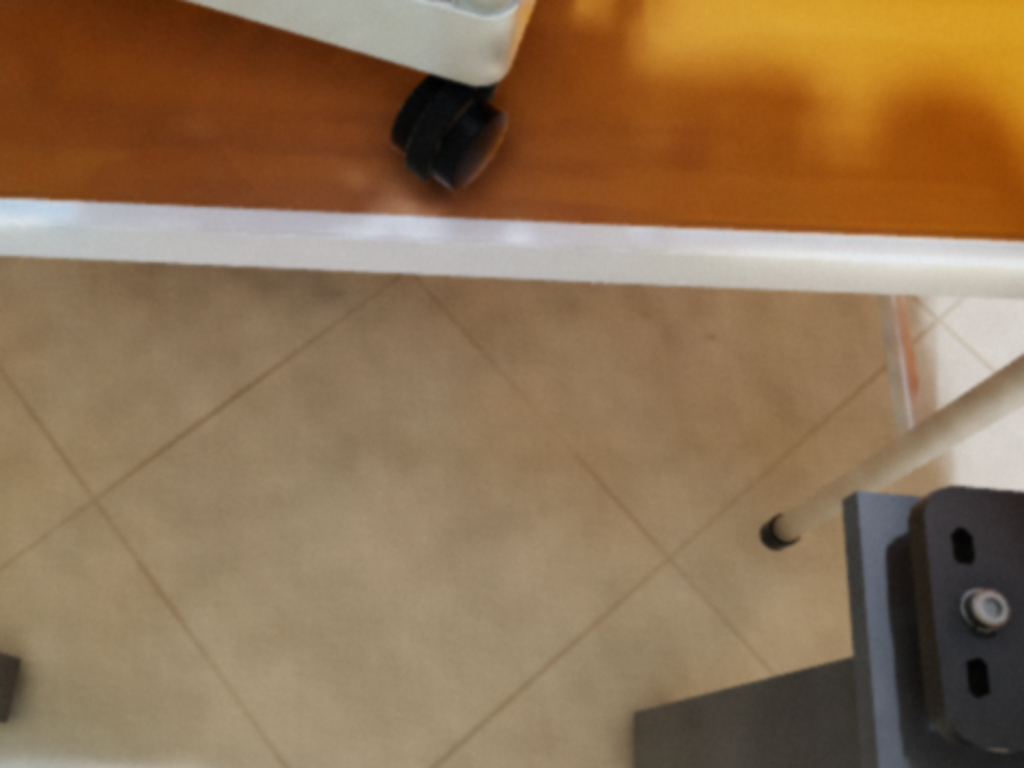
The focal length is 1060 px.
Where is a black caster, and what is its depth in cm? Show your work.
Pixel: (448, 145)
Edge pixels: (401, 107), (498, 146)
Span in the image = √((498 − 401)² + (146 − 107)²) = 105 px
Actual span ≈ 3.7 cm
Depth = focal length × actual span / span in the image = 1060 × 3.7 / 105 = 37.4 cm
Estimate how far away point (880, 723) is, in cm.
30.8
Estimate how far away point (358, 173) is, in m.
0.386
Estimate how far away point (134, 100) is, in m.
0.398
